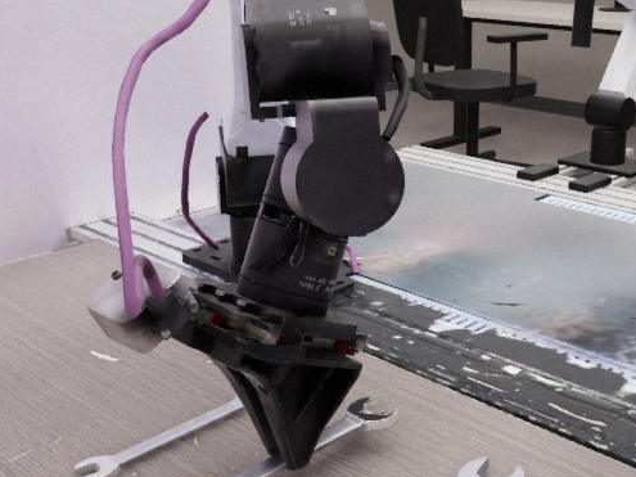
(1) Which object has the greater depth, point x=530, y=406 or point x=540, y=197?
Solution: point x=540, y=197
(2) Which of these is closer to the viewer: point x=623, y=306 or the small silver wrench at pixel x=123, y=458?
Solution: the small silver wrench at pixel x=123, y=458
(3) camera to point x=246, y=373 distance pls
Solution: 52.4 centimetres
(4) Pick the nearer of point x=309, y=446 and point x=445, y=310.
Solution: point x=309, y=446
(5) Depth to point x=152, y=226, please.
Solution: 115.2 centimetres
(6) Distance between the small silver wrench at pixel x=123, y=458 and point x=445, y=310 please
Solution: 35.3 centimetres
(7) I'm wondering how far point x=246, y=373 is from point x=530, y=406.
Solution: 26.2 centimetres
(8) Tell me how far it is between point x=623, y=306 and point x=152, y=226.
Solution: 57.9 centimetres
